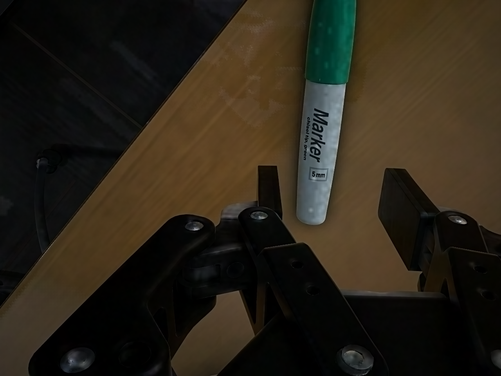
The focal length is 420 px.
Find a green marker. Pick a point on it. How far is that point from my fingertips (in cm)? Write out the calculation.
Where the fingertips would meet: pixel (328, 190), depth ≈ 16.9 cm
Green marker: pixel (328, 98), depth ≈ 21.6 cm
Forward = object depth − fingertip depth = 21.6 − 16.9 = 4.7 cm
Right of the fingertips ≈ 0.9 cm
Down from the fingertips ≈ -4.7 cm
Distance = √(forward² + right² + down²) = √(4.7² + 0.9² + (-4.7)²) = 6.7 cm
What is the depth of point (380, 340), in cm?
8.3
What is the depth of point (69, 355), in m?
0.075
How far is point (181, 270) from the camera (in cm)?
12.5
